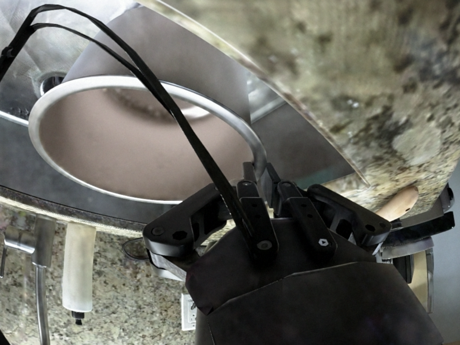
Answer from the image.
the white soap bottle seen at <72, 273> side relative to gripper (left/right) = left
Up/down (gripper camera) from the gripper's centerline to the white soap bottle seen at <72, 273> = down
approach-axis distance from the jaw tips to the white soap bottle seen at <72, 273> (cm) = 2.4
